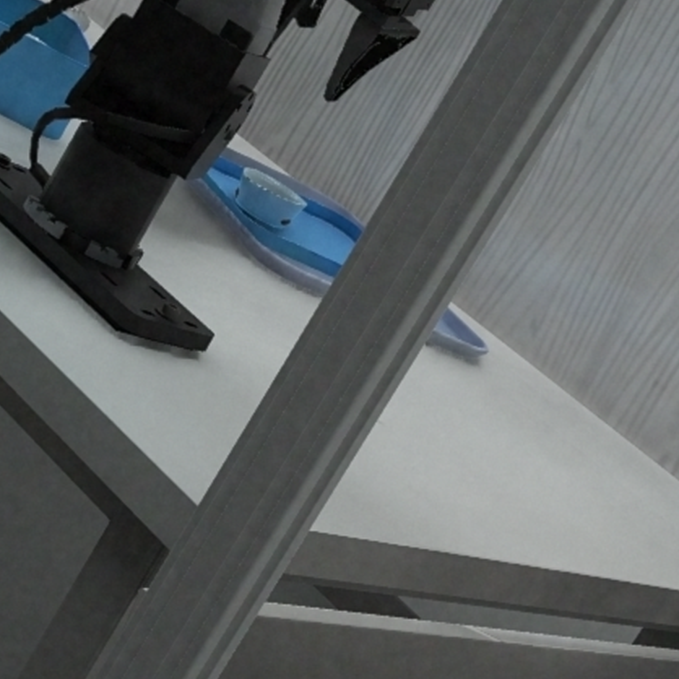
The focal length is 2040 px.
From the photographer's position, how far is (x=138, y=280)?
114.7cm

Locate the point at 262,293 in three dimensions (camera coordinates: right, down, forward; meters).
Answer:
(-0.051, -0.031, 1.360)

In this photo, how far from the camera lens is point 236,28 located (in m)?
1.123

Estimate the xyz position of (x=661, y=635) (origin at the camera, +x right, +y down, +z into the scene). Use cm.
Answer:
(22.7, 20.9, 144.5)

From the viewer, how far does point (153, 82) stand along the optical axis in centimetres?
113.1

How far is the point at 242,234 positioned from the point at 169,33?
13.33 inches

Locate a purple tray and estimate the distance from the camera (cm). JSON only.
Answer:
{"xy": [291, 267], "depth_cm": 142.6}

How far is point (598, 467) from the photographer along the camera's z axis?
4.740ft

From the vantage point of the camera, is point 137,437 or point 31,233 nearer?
point 137,437

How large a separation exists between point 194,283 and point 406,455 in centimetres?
19.1

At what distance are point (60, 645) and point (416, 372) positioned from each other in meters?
0.448

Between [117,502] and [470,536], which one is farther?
[470,536]

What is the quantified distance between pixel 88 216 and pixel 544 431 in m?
0.454

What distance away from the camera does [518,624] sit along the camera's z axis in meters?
3.016

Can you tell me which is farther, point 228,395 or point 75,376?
point 228,395

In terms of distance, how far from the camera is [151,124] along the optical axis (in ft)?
3.699

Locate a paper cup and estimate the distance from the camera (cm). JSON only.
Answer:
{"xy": [263, 205], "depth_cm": 154.6}

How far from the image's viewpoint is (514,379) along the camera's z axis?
5.130 ft

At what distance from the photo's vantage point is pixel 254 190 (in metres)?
1.546
